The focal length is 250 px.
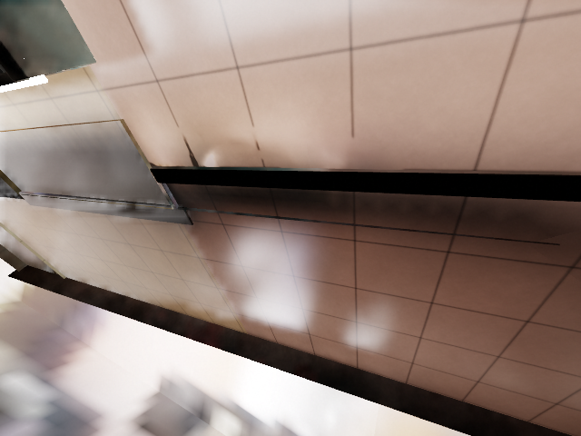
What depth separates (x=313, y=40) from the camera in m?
0.298

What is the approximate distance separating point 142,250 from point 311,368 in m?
0.752

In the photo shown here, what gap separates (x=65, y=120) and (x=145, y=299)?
0.973 meters

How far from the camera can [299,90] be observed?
0.341 m

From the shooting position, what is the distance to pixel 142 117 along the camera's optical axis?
47.3 centimetres

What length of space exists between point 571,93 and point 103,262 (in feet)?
4.806

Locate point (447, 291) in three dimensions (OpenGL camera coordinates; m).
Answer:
(0.310, -0.145, -0.487)

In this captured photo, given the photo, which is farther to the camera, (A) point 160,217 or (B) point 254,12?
(A) point 160,217

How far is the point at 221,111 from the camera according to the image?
1.327ft

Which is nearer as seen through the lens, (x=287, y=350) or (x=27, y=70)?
(x=27, y=70)

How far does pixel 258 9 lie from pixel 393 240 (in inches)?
15.82

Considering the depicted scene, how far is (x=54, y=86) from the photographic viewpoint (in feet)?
1.651

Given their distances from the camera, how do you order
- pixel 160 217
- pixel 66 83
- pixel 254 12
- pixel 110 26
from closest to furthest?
pixel 254 12 → pixel 110 26 → pixel 66 83 → pixel 160 217

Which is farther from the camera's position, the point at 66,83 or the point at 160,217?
the point at 160,217

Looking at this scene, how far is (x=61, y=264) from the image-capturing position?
1.405m

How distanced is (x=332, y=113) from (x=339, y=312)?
53.0 centimetres

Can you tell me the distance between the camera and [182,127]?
45.5 cm

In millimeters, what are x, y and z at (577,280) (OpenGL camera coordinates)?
(440, -95, -377)

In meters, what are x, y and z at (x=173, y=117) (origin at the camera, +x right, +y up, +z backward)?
(-0.212, 0.182, -0.447)

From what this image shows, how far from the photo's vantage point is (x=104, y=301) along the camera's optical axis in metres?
1.349

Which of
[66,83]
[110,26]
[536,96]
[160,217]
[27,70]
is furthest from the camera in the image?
[160,217]

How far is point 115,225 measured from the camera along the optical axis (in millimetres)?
823

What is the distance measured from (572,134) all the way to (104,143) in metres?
0.795
